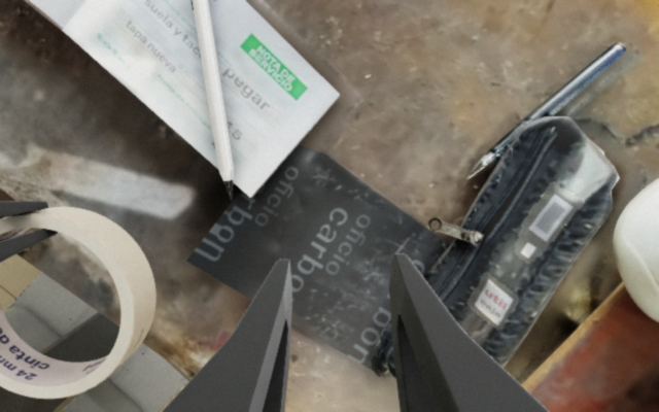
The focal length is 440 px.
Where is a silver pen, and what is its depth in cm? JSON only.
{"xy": [565, 93], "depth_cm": 29.0}
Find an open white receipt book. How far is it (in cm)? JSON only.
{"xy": [266, 70], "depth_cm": 28.4}
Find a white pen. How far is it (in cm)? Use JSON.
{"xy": [226, 169], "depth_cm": 28.1}
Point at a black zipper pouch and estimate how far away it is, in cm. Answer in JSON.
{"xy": [544, 242], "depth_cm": 27.6}
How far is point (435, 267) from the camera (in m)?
0.300
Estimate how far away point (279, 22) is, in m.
0.294
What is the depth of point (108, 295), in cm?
31.4
